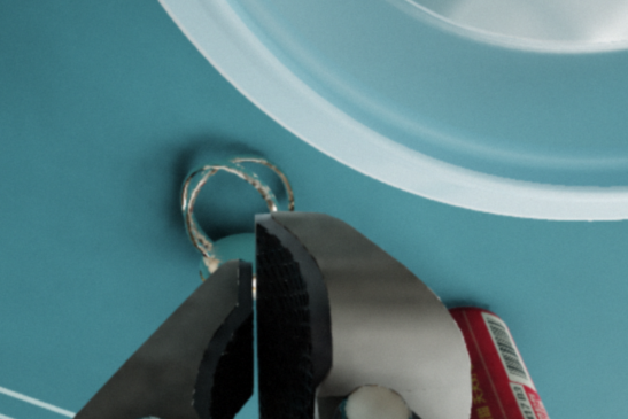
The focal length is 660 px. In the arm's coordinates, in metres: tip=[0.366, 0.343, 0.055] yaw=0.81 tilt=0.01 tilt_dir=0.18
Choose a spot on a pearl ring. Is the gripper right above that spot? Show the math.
Pearl ring: at (235, 248)
Going straight down, the gripper lands at: (247, 122)
Gap right in the picture ≈ -0.004 m
Gap up in the picture ≈ -0.035 m
Picture right, in the arm's axes = (cos(yaw), sin(yaw)) = (cos(0.81), sin(0.81)) = (0.689, 0.724)
Picture up, in the arm's axes = (-sin(yaw), cos(yaw)) = (-0.724, 0.689)
Move = gap right × picture right + gap up × picture up = -0.004 × (0.689, 0.724) + (-0.035) × (-0.724, 0.689) = (0.023, -0.027) m
Goal = tip + move = (0.366, 0.343) + (0.023, -0.027) = (0.389, 0.316) m
Distance to move = √(0.023² + (-0.027)²) = 0.035 m
Lined up (within 0.02 m)? 0.035 ≥ 0.02, so no
